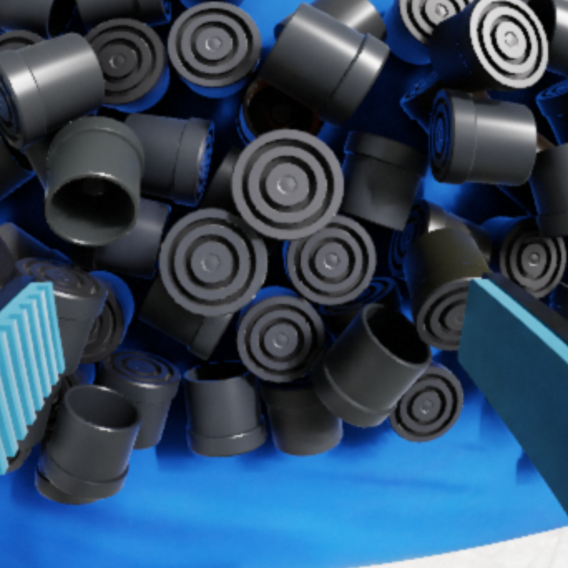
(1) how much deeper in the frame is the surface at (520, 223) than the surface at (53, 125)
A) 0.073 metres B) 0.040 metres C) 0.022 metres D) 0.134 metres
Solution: B
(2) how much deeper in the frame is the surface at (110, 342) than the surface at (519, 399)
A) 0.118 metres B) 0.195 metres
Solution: A
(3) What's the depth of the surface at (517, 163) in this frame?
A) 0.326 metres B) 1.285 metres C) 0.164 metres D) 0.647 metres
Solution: C
